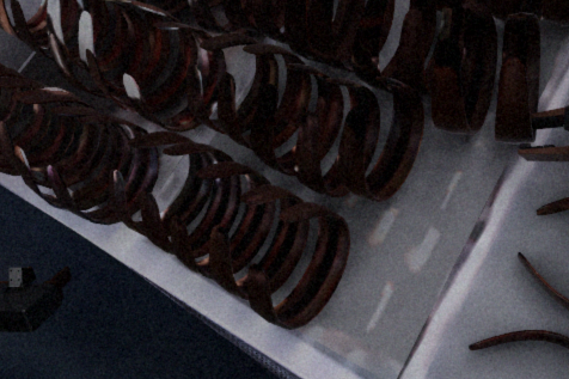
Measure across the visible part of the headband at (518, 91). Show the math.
Actual size ≈ 13.6 cm
Edges: (514, 144), (524, 13)
Size in pixels = √((524 - 514)² + (144 - 13)²) = 131 px
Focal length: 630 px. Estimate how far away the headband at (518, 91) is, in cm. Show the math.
Distance from the camera = focal length × actual size / size in pixels = 630 × 13.6 / 131 = 65.4 cm
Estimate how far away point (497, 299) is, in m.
0.663
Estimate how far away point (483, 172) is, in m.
0.728
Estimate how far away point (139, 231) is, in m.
0.733
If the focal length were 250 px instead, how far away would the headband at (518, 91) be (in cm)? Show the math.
Distance from the camera = focal length × actual size / size in pixels = 250 × 13.6 / 131 = 26.0 cm
